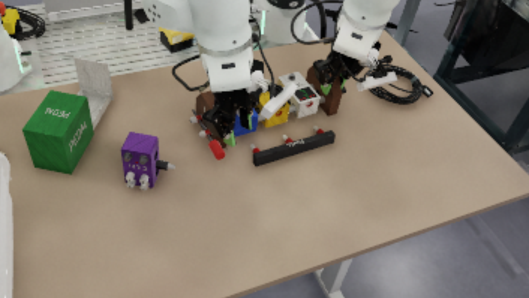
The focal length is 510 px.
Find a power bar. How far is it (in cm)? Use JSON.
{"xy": [300, 144], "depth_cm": 102.4}
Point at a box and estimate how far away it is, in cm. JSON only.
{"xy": [72, 114], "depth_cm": 92.1}
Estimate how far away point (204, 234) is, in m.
0.886
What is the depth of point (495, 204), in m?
0.992
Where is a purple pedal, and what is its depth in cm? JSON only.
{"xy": [134, 149], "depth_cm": 88.3}
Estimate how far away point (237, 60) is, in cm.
78.3
